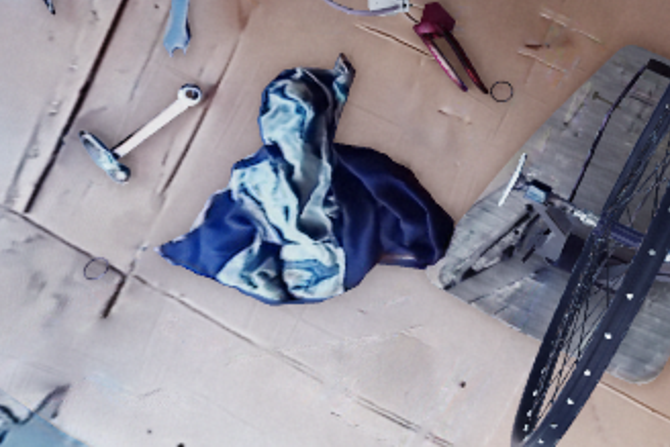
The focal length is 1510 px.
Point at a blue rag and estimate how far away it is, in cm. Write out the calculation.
Pixel: (301, 209)
Opposite edges: (251, 155), (418, 269)
Span in the image = √((418 - 251)² + (269 - 155)²) = 202 px
Actual span ≈ 29.3 cm
Depth = focal length × actual span / span in the image = 1510 × 29.3 / 202 = 219.0 cm
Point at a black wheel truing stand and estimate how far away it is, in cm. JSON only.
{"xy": [587, 188], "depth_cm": 216.6}
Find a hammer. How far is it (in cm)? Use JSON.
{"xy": [109, 162], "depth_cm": 225.2}
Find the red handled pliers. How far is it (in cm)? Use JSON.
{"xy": [427, 29], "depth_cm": 226.0}
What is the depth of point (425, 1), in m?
2.283
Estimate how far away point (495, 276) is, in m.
2.151
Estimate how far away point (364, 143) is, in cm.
223.9
